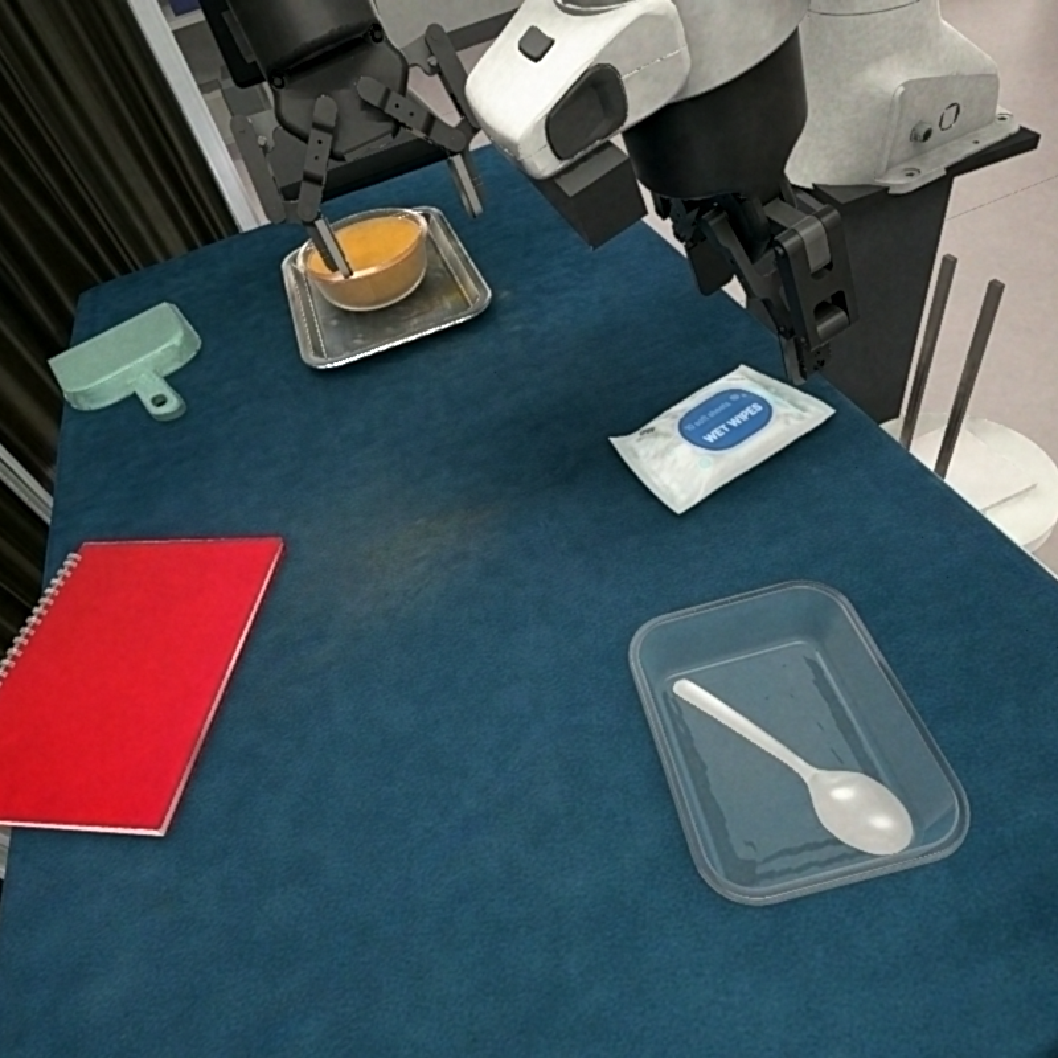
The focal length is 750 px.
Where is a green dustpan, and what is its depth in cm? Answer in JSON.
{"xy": [86, 388], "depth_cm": 71.4}
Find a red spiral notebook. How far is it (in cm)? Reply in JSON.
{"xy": [78, 688], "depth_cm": 48.3}
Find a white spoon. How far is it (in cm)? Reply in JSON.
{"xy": [873, 811], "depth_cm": 34.7}
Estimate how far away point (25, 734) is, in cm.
46.7
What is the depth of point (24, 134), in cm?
86.2
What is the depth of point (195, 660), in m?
0.48
